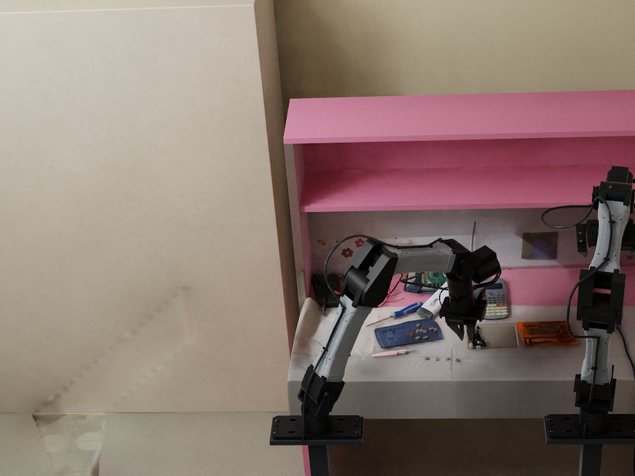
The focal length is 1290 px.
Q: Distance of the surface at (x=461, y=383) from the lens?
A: Measured from the camera, the surface at (x=461, y=383) is 3.05 m away.
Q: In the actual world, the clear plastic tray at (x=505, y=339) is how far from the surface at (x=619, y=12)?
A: From the clear plastic tray at (x=505, y=339) to the surface at (x=619, y=12) it is 0.93 m.
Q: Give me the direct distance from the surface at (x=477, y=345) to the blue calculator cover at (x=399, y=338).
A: distance from the surface at (x=477, y=345) to the blue calculator cover at (x=399, y=338) is roughly 0.19 m
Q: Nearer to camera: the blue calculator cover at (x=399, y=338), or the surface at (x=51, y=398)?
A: In the comparison between the blue calculator cover at (x=399, y=338) and the surface at (x=51, y=398), the closer to the camera is the blue calculator cover at (x=399, y=338).
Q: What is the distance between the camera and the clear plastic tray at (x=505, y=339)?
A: Looking through the camera, the clear plastic tray at (x=505, y=339) is about 3.16 m away.
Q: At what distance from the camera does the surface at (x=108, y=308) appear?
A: The picture puts the surface at (x=108, y=308) at a depth of 3.64 m.
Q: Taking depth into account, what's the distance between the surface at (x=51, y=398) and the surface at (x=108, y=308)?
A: Measured in 3D, the distance from the surface at (x=51, y=398) to the surface at (x=108, y=308) is 0.41 m.
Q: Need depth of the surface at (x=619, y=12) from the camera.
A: Looking through the camera, the surface at (x=619, y=12) is about 3.39 m away.
